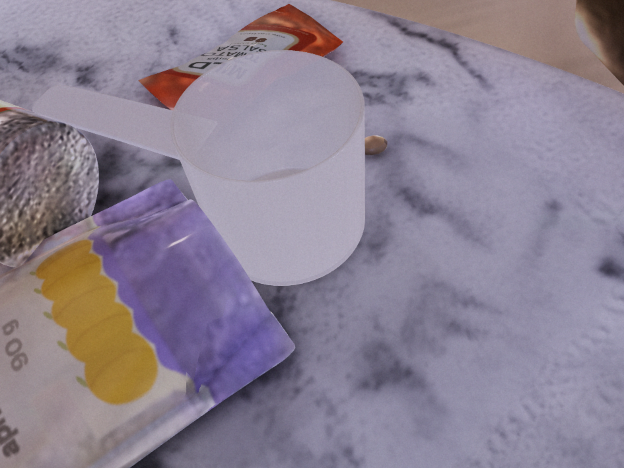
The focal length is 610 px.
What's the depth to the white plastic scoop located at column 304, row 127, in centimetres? 18.4 cm from the camera.
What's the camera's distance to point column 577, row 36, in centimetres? Somewhere near 136.8 cm.
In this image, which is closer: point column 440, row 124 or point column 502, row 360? Point column 502, row 360, by the look of it.
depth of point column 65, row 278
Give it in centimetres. Estimated at 15.2 cm.
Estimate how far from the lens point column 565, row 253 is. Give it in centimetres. Estimated at 17.4 cm.
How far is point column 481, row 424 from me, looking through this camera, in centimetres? Depth: 14.8 cm.
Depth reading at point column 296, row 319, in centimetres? Its depth is about 16.8 cm.
